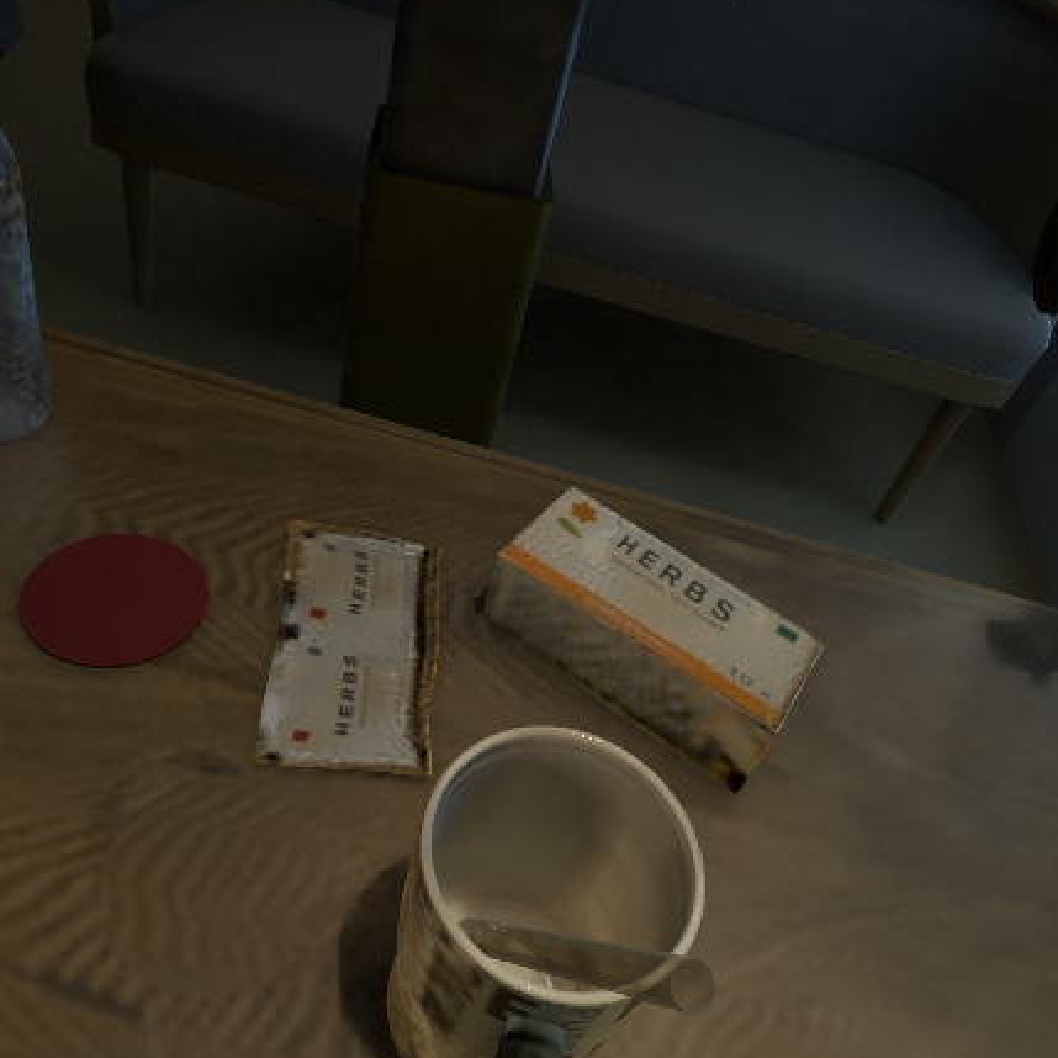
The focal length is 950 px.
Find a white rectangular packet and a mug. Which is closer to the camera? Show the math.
White rectangular packet: at (358, 642), depth ≈ 48.9 cm
Mug: at (492, 834), depth ≈ 36.2 cm
Compare the depths: 36.2 < 48.9
Answer: mug
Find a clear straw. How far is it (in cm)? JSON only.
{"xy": [627, 977], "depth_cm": 24.6}
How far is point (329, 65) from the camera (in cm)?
168.6
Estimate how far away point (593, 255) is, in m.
1.551
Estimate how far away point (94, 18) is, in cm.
159.4
